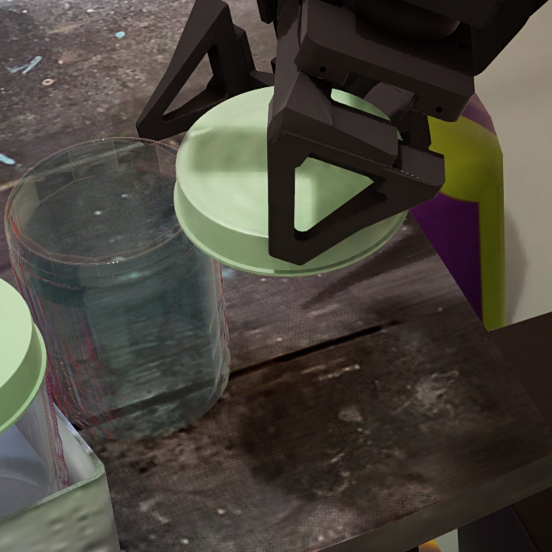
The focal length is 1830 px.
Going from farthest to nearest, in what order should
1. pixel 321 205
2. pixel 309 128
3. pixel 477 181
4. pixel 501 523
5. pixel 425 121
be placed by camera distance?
1. pixel 477 181
2. pixel 501 523
3. pixel 425 121
4. pixel 321 205
5. pixel 309 128

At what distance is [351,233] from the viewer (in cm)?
69.2

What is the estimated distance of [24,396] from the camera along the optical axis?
2.354ft

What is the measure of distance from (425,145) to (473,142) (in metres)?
0.923

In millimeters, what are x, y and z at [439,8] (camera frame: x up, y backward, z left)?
(94, -641, -57)

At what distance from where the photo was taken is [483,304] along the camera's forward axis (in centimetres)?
183.0

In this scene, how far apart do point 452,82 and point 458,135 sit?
45.05 inches

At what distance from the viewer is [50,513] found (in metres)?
0.749

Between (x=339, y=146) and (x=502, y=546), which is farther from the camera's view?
(x=502, y=546)

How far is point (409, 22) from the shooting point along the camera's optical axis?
65.7 cm

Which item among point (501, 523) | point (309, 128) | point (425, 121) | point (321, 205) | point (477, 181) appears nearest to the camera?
point (309, 128)

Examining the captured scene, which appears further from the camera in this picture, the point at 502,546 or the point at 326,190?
the point at 502,546

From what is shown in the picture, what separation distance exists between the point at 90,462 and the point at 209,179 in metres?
0.132

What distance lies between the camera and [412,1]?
0.640m

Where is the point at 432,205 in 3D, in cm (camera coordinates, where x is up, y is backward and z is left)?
(6.7, -172.8, -14.8)

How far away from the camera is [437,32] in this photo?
2.185ft

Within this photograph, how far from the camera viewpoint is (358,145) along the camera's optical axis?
2.118 feet

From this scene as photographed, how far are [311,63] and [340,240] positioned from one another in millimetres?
82

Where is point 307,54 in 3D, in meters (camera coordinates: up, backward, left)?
(0.078, -0.642, -0.011)

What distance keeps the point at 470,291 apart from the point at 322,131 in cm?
117.7

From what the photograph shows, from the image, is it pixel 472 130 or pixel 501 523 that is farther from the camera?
pixel 472 130

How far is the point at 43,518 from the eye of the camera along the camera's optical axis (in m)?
0.748

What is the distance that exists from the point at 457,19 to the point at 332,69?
4.7 cm
